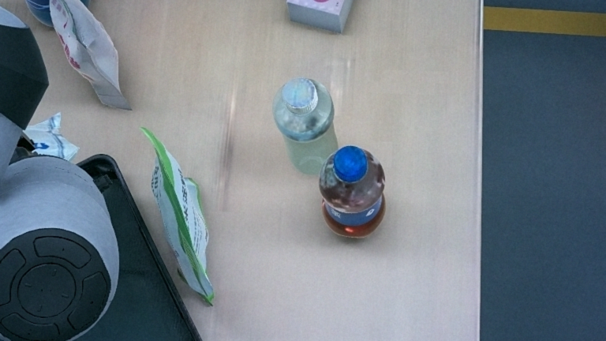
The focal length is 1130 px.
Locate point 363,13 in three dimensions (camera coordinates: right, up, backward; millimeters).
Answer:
(66, 172, -1241)

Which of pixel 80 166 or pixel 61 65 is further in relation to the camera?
pixel 61 65

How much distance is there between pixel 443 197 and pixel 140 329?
0.34m

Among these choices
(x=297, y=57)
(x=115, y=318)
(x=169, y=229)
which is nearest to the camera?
(x=169, y=229)

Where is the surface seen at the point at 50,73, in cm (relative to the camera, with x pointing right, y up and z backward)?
(-28.0, 10.7, -125.0)

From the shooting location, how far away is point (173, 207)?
101.6cm

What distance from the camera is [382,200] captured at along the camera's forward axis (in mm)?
1116

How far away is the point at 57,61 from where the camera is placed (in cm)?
125.5

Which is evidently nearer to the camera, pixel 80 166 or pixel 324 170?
pixel 324 170

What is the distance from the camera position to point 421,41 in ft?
4.01

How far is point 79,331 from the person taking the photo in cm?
63.5

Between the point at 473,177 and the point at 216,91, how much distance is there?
292mm

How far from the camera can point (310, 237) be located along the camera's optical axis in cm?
115.7

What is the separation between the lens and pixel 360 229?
3.651ft

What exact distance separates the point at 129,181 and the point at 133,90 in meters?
0.10

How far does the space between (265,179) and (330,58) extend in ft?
0.50

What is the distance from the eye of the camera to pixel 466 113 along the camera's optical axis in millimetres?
1189
